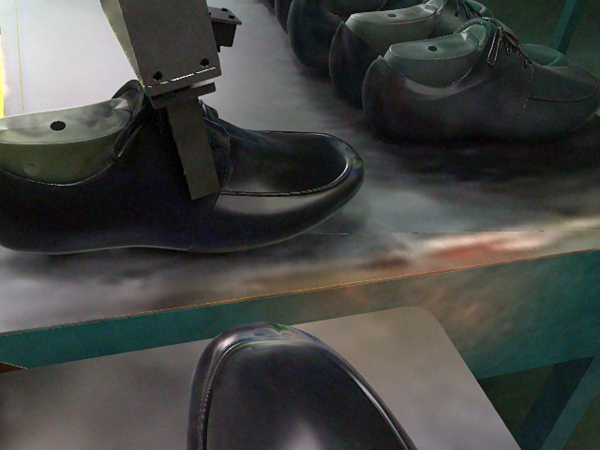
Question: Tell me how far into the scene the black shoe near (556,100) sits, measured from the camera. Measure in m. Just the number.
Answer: 0.71

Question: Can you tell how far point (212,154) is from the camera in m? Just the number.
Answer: 0.47

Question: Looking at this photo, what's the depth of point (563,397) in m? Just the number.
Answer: 0.81

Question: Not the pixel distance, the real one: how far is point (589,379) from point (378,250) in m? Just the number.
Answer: 0.38

